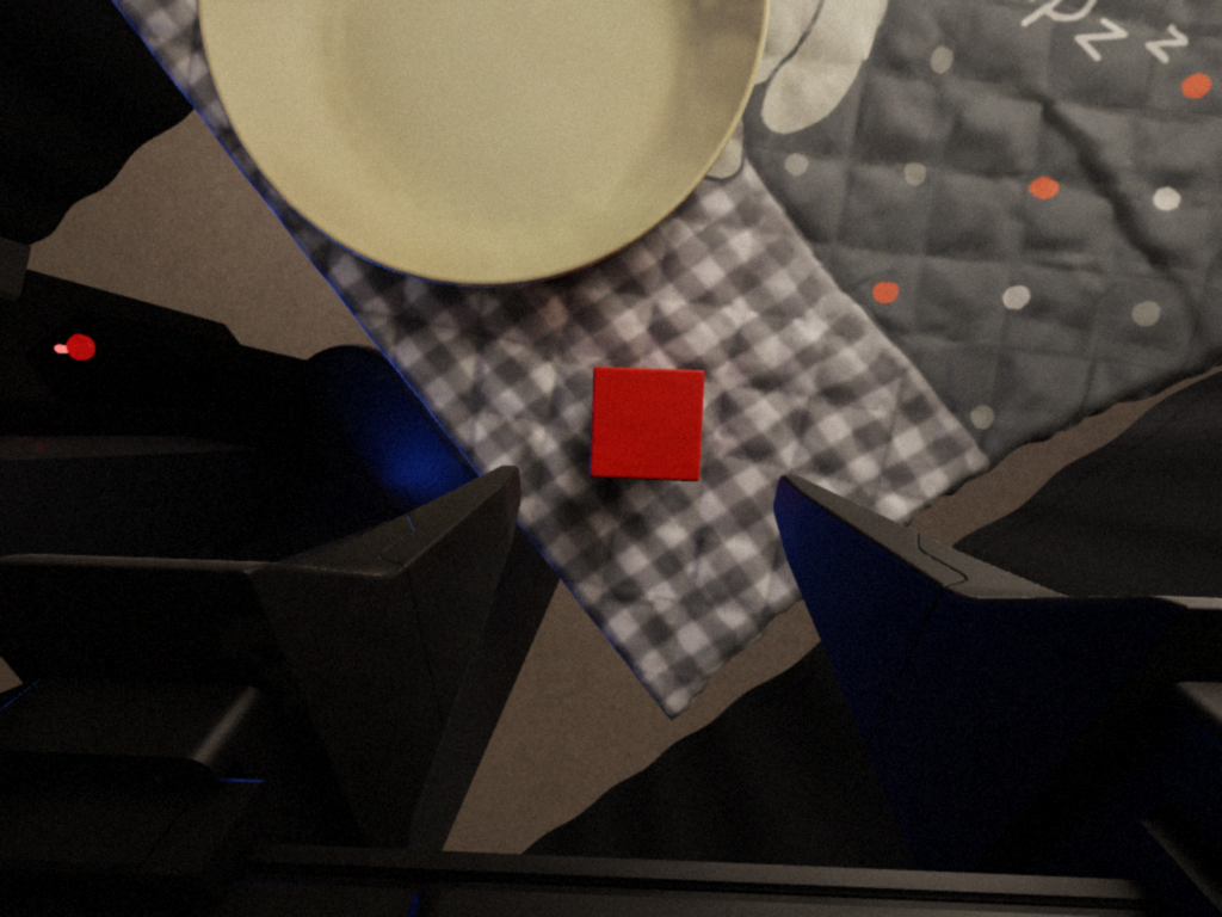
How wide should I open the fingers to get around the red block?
It measures about 0.031 metres.
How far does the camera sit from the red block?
The red block sits about 0.127 metres away.
